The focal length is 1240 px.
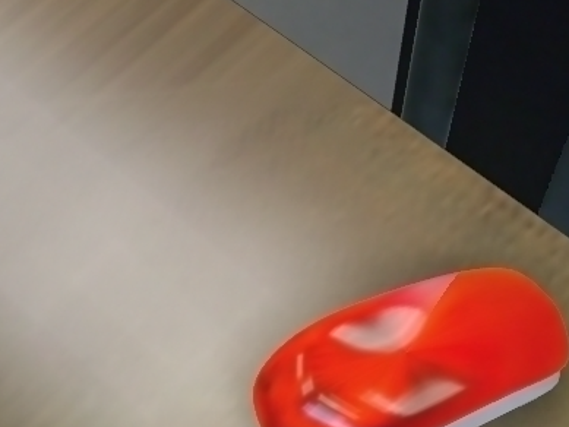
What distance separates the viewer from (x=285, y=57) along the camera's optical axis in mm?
299

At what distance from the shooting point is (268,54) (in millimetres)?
299

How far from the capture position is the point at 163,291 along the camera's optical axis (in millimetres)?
268

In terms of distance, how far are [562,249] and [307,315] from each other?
0.06m

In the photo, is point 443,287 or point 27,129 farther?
point 27,129

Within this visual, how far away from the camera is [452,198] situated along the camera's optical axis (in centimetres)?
28.0

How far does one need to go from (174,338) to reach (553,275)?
83 millimetres

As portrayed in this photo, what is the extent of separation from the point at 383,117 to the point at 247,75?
0.03m

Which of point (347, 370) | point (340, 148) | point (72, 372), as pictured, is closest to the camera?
point (347, 370)

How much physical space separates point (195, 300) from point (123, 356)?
20mm

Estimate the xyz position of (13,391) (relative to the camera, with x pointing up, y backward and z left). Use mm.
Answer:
(-37, -257, 56)

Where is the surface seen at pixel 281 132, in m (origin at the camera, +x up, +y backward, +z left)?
(0.019, -0.288, 0.001)

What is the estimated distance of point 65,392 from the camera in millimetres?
257

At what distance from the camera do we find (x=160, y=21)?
0.30 m

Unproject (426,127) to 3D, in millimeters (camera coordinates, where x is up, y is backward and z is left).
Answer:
(54, -774, -89)

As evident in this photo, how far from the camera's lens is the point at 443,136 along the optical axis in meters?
0.79

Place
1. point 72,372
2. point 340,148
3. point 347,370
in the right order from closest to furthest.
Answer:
point 347,370 < point 72,372 < point 340,148

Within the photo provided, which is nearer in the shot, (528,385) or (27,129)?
(528,385)

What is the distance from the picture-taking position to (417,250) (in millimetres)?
274

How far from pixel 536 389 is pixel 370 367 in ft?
0.12

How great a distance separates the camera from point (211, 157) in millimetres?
285

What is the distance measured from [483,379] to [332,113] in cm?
8.7
